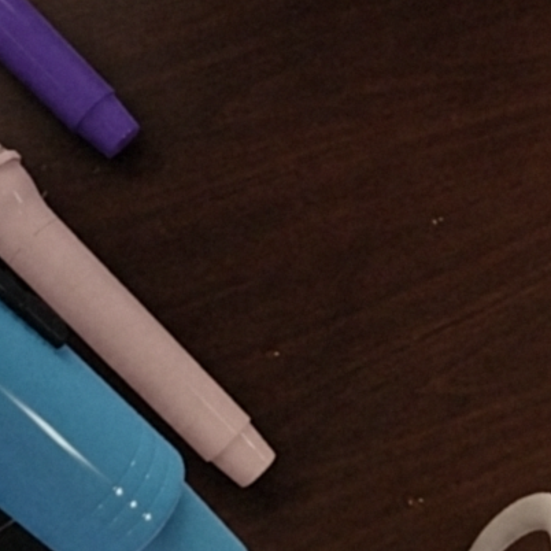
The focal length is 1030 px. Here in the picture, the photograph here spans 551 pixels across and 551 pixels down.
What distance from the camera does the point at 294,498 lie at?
543 millimetres

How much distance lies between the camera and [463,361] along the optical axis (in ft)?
1.937

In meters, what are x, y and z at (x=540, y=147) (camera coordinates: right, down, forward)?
(0.162, -0.078, 0.644)

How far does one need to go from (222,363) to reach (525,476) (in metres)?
0.183

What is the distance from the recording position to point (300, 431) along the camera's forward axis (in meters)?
0.554

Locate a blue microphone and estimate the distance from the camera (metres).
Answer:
(137, 500), 0.198 metres

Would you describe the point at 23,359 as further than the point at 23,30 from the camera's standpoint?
No

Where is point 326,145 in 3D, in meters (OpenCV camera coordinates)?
(0.030, -0.075, 0.607)

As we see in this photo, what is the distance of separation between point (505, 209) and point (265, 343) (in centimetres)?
17.3

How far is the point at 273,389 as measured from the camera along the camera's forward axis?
0.557 metres

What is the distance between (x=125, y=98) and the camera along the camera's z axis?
58.3cm

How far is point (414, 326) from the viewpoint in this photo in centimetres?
58.9

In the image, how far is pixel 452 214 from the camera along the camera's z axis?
24.23 inches

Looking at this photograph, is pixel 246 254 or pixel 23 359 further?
pixel 246 254

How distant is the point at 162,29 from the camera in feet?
1.972

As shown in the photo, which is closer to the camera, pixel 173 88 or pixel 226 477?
pixel 226 477

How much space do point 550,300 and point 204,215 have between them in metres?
0.211

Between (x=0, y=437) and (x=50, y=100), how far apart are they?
0.390m
